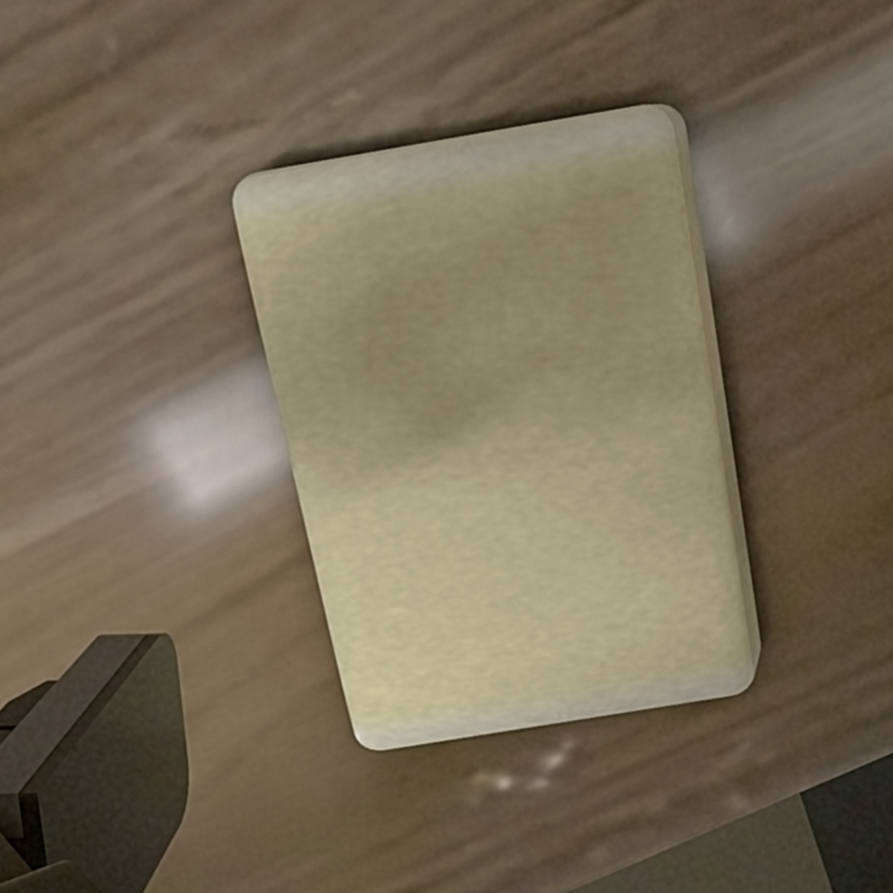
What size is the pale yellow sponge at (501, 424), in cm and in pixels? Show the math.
Real span ~ 10.2 cm
Opposite edges: (454, 137), (550, 723)
Apparent span = sqrt((550 - 454)**2 + (723 - 137)**2) = 594 px
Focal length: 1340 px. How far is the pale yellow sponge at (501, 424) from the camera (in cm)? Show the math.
Distance = focal length * real span / apparent span = 1340 * 10.2 / 594 = 23.0 cm
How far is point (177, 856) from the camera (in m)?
0.263
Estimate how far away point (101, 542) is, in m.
0.247
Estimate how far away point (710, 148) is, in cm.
22.9
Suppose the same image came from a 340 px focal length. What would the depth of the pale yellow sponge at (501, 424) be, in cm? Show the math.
Distance = focal length * real span / apparent span = 340 * 10.2 / 594 = 5.8 cm
